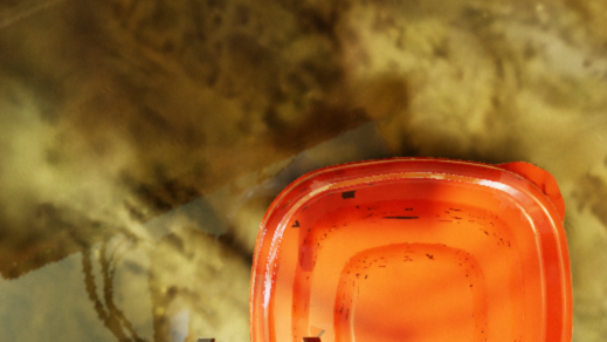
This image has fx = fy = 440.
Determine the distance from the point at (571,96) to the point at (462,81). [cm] That's roughly 5.5 centimeters.
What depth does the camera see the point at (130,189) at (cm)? Estimated at 21.7 centimeters.
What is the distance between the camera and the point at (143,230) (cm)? Around 21.8 centimeters.
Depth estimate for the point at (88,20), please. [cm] 21.3 centimeters from the camera.
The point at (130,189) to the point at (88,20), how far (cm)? Just about 8.5 centimeters.
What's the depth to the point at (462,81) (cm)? I'd say 22.6 centimeters.
